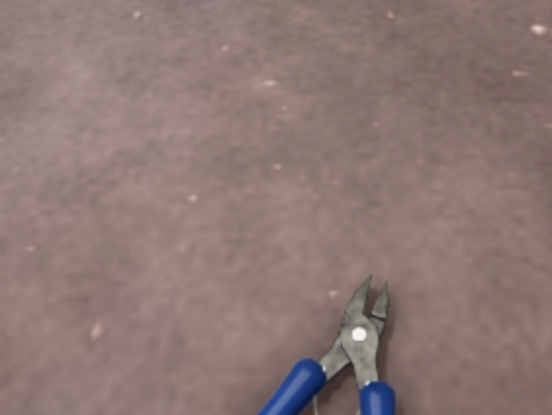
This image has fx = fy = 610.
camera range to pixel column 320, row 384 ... 19.0 centimeters
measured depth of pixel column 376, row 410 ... 18.1 centimeters
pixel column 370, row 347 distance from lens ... 19.6 centimeters
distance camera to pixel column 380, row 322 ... 20.2 centimeters
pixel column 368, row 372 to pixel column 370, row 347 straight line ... 0.8 centimeters
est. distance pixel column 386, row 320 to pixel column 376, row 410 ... 3.1 centimeters
